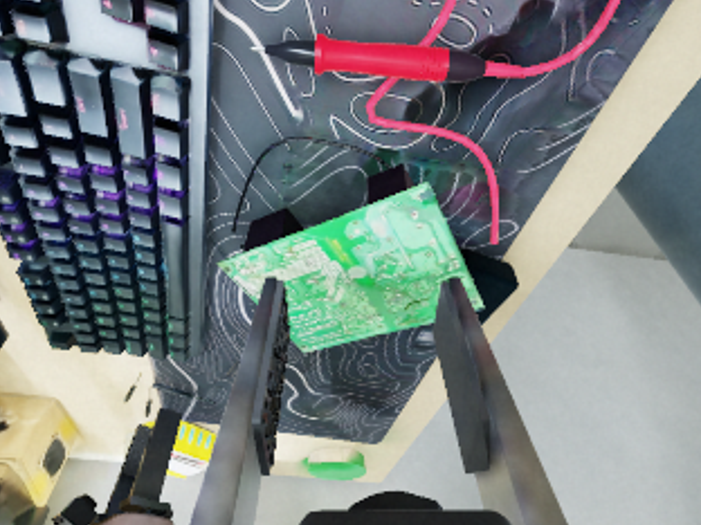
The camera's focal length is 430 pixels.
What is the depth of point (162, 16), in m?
0.191
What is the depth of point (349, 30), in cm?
21.8
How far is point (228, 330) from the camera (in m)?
0.414
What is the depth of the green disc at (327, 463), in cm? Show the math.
Actual size ≈ 8.1 cm
Edge pixels: (308, 463), (363, 463)
Size in pixels = 363 − 308 = 55 px
Distance from the camera = focal length × actual size / size in pixels = 430 × 8.1 / 55 = 63.3 cm
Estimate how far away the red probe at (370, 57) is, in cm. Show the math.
Actual size ≈ 14.0 cm
Edge pixels: (249, 49), (521, 67)
Size in pixels = √((521 − 249)² + (67 − 49)²) = 273 px
Distance from the camera = focal length × actual size / size in pixels = 430 × 14.0 / 273 = 22.1 cm
